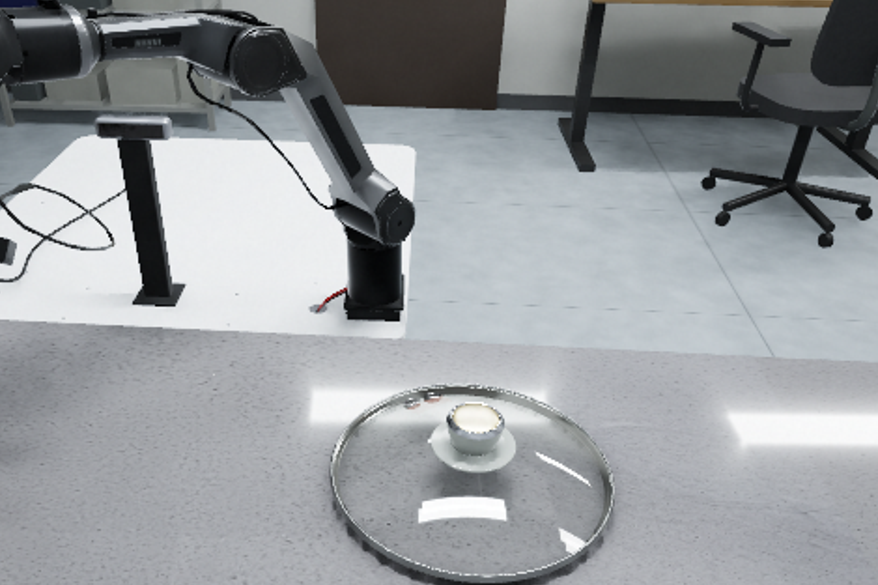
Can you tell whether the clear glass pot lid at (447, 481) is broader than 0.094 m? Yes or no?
Yes
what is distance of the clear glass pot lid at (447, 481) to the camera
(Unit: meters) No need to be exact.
0.62 m
